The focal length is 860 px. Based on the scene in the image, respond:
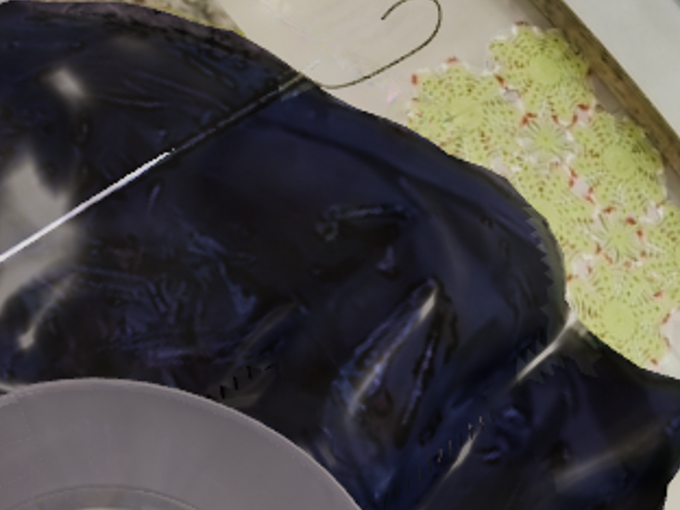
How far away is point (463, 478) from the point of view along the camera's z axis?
0.284 meters

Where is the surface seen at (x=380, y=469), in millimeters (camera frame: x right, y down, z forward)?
(14, 67, 263)

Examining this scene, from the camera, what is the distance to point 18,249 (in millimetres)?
270

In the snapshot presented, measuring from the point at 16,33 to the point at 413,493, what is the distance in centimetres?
21.6

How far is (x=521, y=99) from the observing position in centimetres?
170.2

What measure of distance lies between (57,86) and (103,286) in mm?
76

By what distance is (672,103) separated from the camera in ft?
5.058

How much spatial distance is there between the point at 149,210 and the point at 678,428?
20.4 centimetres

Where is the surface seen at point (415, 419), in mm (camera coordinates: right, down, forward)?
(25, 52, 271)

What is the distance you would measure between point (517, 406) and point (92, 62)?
0.650 feet

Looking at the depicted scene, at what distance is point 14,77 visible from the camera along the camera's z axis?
0.283 metres

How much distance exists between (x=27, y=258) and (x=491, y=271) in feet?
0.532

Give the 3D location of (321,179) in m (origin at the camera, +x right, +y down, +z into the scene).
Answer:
(-0.006, -0.026, 0.297)

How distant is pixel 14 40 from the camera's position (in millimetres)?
290

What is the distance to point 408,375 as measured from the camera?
27.1 centimetres

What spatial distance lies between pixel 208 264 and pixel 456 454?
108 mm

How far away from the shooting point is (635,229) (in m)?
1.650

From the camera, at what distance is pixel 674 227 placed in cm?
167.4
